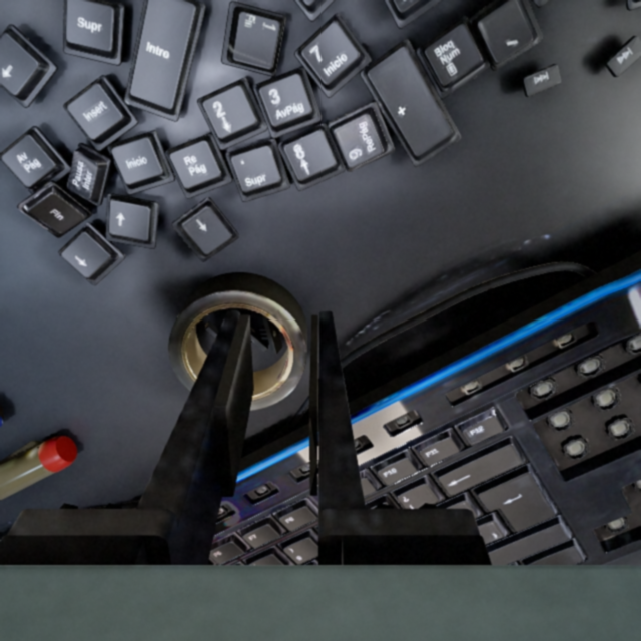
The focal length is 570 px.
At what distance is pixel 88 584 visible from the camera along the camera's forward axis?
82 millimetres

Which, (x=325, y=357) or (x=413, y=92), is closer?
(x=325, y=357)

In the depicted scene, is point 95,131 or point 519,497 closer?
point 95,131

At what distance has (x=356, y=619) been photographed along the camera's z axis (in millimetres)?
76

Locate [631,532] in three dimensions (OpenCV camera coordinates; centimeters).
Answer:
(14.4, 9.8, 26.4)

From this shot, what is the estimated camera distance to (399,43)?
0.178 meters

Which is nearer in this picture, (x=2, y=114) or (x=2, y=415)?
(x=2, y=114)

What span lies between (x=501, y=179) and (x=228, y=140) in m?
0.096

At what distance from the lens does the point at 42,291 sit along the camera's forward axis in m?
0.222

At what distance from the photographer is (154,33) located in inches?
6.85

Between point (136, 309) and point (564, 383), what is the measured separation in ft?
0.552

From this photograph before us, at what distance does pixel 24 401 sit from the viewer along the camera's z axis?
0.802 ft

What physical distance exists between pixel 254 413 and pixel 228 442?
0.355ft

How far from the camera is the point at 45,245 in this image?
0.701 feet

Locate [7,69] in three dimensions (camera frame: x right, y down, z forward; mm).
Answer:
(-97, -78, 178)

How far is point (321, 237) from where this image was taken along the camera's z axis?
21.2 centimetres

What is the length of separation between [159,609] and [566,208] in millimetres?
189
